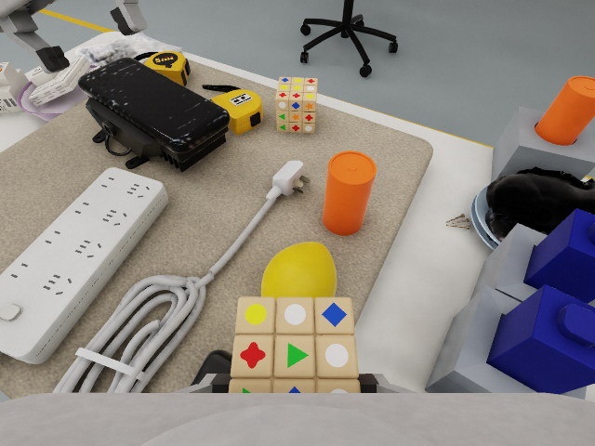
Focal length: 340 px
For the white coiled power cord near column 122, row 368 versus the black box near column 120, row 106, the deeper object is the black box.
For the white power strip near column 100, row 243 versus the spot at column 135, row 400, the deeper object is the white power strip near column 100, row 243.
For the spot at column 410, row 276 versus the spot at column 316, row 317, the deeper object is the spot at column 410, row 276.
For the spot at column 33, row 326 versus the spot at column 37, row 413, the deeper object is the spot at column 33, row 326.
For the spot at column 56, row 347 versus the spot at column 460, row 197, the deeper object is the spot at column 460, row 197.
The direct distance between the white power strip near column 100, row 243 and the white coiled power cord near column 122, row 368 works out to 5 in.
Straight-line distance, the spot at column 33, row 326 to the black box near column 120, row 106: 11 in.
The distance separating the spot at column 460, row 197 and the spot at column 410, row 276 is roughly 6 in.
